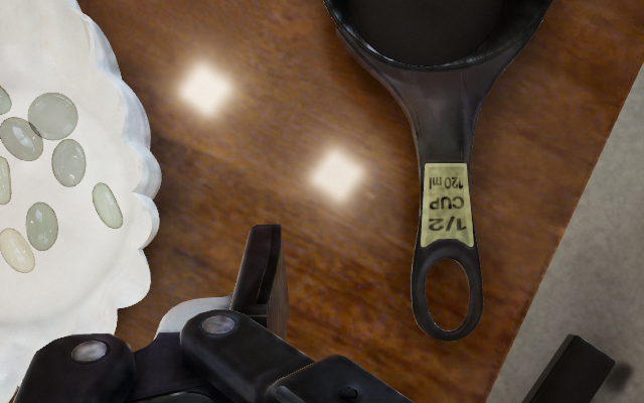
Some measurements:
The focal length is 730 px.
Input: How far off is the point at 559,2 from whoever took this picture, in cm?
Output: 27.9 cm
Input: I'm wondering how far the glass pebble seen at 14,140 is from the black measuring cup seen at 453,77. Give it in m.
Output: 0.155 m
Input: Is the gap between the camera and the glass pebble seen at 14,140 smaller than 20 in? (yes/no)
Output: Yes
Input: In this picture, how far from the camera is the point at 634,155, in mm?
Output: 1039 mm
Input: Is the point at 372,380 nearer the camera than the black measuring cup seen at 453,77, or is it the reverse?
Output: The point at 372,380
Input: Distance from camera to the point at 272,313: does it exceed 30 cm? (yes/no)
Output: No
